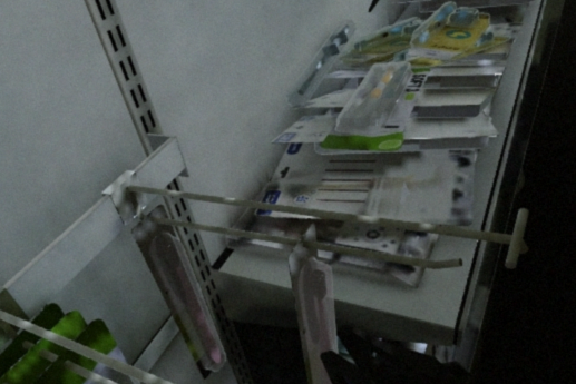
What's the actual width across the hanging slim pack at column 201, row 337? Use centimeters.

3.4cm

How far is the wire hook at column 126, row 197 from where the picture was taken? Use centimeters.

38.9cm

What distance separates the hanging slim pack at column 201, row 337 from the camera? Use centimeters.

48.5cm

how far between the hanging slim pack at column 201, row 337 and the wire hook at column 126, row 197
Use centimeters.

16.9cm

